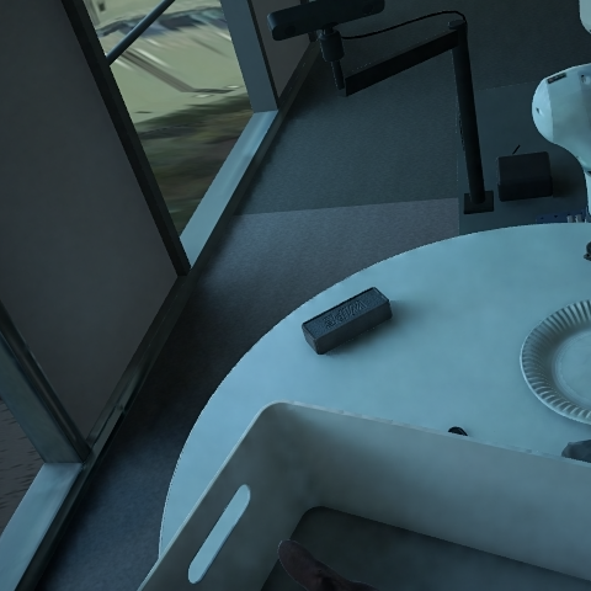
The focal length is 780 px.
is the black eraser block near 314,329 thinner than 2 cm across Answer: no
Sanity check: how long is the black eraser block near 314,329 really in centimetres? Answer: 13.0 cm
